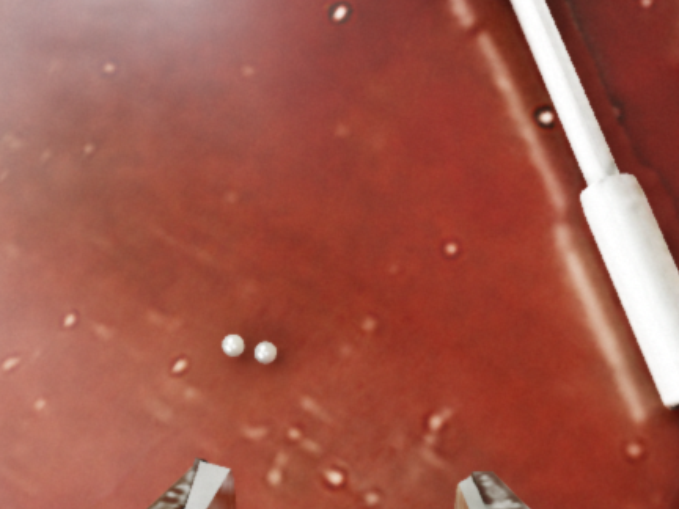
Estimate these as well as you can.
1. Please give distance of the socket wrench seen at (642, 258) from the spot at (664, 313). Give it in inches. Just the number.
0.5
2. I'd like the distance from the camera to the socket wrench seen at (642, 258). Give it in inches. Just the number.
8.8
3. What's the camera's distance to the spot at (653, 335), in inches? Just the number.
8.7
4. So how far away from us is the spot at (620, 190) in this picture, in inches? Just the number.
9.0
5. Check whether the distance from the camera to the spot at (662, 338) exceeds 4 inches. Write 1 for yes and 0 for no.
1
